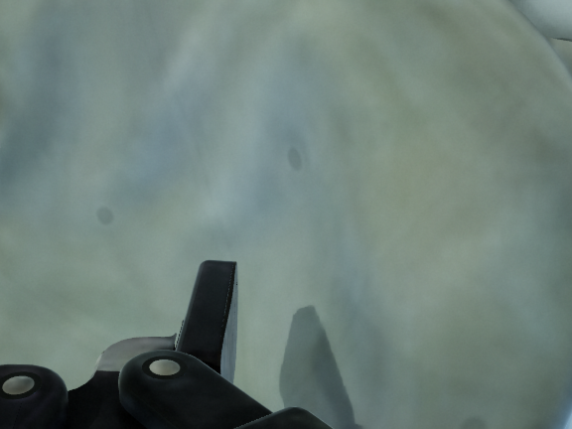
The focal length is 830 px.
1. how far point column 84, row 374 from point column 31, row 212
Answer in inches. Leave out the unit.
1.8
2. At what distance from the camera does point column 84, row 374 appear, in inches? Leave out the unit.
8.4
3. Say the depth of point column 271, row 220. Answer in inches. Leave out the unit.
7.3
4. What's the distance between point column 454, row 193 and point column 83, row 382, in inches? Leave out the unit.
4.7
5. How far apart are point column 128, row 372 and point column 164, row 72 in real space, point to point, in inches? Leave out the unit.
3.7
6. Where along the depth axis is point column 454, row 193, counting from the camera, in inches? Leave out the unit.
5.3
